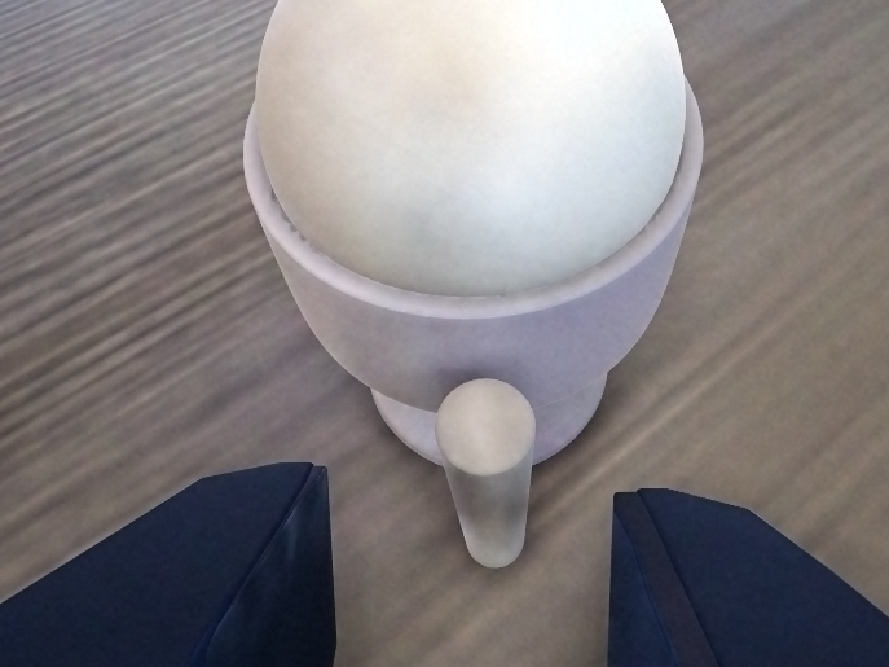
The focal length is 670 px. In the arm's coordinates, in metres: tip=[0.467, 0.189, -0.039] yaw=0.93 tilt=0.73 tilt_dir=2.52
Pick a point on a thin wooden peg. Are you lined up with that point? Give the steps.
Thin wooden peg: pixel (492, 526)
Spot straight below the gripper: (491, 633)
Offset right in the picture ≈ 0.000 m
Offset up in the picture ≈ 0.009 m
Picture right, in the arm's axes = (cos(yaw), sin(yaw)) = (cos(0.93), sin(0.93)) = (0.598, 0.802)
Picture up, in the arm's axes = (-sin(yaw), cos(yaw)) = (-0.802, 0.598)
Move = offset right × picture right + offset up × picture up = 0.000 × (0.598, 0.802) + 0.009 × (-0.802, 0.598) = (-0.007, 0.005) m
Goal = tip + move = (0.467, 0.189) + (-0.007, 0.005) = (0.460, 0.194) m
Distance to move = √((-0.007)² + 0.005²) = 0.009 m
Lined up (within 0.02 m)? 0.009 < 0.02, so yes
